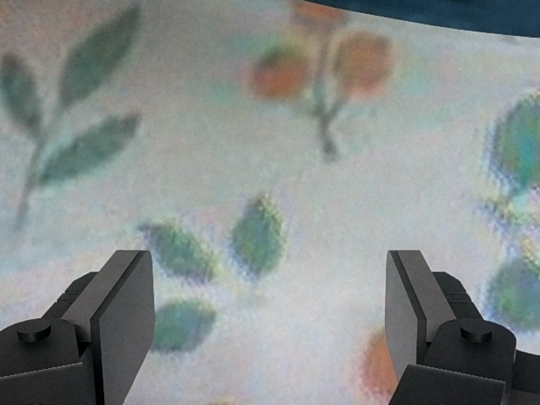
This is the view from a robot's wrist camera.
teleop check: sideways distance from claw to pixel <13, 16>?
[a] right: 9.4 centimeters
[b] left: 9.4 centimeters
Answer: b
Please state the horizontal and vertical adjustment that aligns the gripper's axis with pixel <209, 298>.
[a] left: 2.2 centimeters; up: 2.8 centimeters
[b] left: 2.2 centimeters; down: 2.8 centimeters
[c] right: 2.2 centimeters; up: 2.8 centimeters
[d] right: 2.2 centimeters; down: 2.8 centimeters
Answer: b
How far ahead of the fingertips is pixel <13, 16>, measured along the gripper's pointing direction?
[a] 14.4 centimeters
[b] 20.2 centimeters
[c] 10.2 centimeters
[d] 28.4 centimeters
Answer: c
